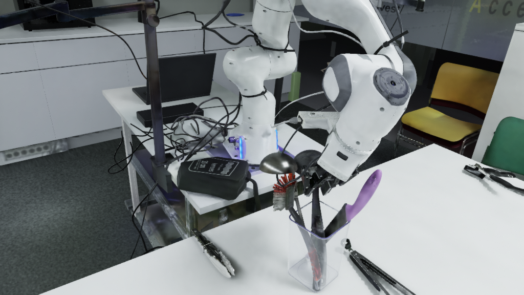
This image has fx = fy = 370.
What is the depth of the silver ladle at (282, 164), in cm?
85.3
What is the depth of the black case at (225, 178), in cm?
116.5
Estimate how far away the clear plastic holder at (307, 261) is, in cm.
84.6
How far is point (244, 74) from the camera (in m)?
1.110
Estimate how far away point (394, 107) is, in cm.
59.0
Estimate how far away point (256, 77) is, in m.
1.131
